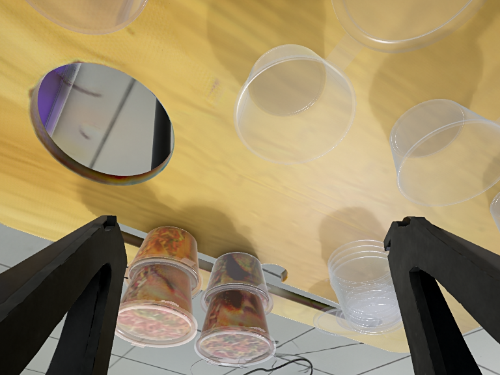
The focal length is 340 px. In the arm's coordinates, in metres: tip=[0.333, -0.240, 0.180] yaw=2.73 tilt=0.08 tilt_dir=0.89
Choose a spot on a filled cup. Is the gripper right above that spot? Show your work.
Filled cup: at (152, 315)
Going straight down, the gripper lands at: (251, 75)
Gap right in the picture ≈ -0.057 m
Gap up in the picture ≈ -0.120 m
Picture right, in the arm's axes = (cos(yaw), sin(yaw)) = (cos(2.73), sin(2.73)) = (-0.916, 0.400)
Picture up, in the arm's axes = (-sin(yaw), cos(yaw)) = (-0.400, -0.916)
Move = gap right · picture right + gap up · picture up = -0.057 · (-0.916, 0.400) + (-0.120) · (-0.400, -0.916) = (0.100, 0.087) m
New position = tip + move = (0.333, -0.240) + (0.100, 0.087) = (0.433, -0.153) m
Length of the move = √(0.100² + 0.087²) = 0.133 m
Lined up (within 0.02 m)? 0.133 ≥ 0.02, so no
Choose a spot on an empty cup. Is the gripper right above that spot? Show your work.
Empty cup: at (289, 111)
Going straight down, the gripper lands at: (251, 75)
Gap right in the picture ≈ 0.020 m
Gap up in the picture ≈ -0.019 m
Picture right, in the arm's axes = (cos(yaw), sin(yaw)) = (cos(2.73), sin(2.73)) = (-0.916, 0.400)
Picture up, in the arm's axes = (-sin(yaw), cos(yaw)) = (-0.400, -0.916)
Move = gap right · picture right + gap up · picture up = 0.020 · (-0.916, 0.400) + (-0.019) · (-0.400, -0.916) = (-0.011, 0.025) m
New position = tip + move = (0.333, -0.240) + (-0.011, 0.025) = (0.322, -0.215) m
Length of the move = √((-0.011)² + 0.025²) = 0.027 m
Lined up (within 0.02 m)? 0.027 ≥ 0.02, so no
